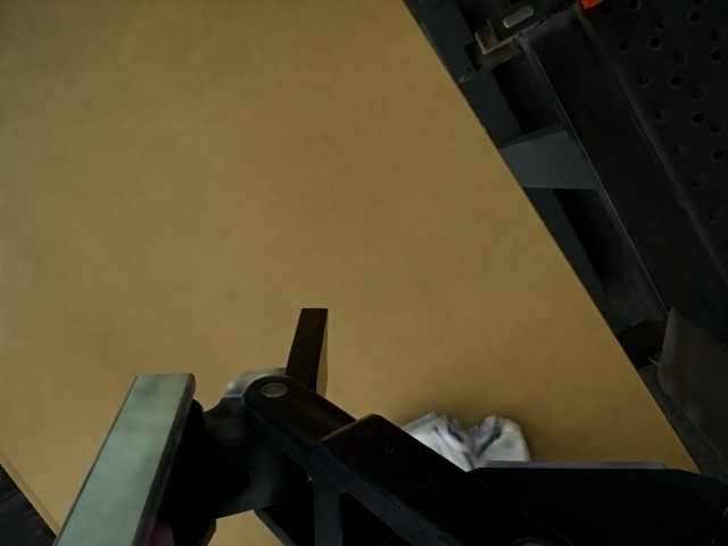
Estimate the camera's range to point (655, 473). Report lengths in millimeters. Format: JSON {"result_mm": 93}
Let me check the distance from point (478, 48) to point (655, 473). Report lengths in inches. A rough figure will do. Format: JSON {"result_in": 15}
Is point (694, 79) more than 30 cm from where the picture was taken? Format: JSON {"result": true}
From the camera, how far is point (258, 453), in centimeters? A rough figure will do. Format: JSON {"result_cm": 11}
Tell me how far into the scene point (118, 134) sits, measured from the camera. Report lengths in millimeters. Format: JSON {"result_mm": 437}
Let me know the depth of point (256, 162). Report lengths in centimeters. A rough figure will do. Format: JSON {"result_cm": 44}
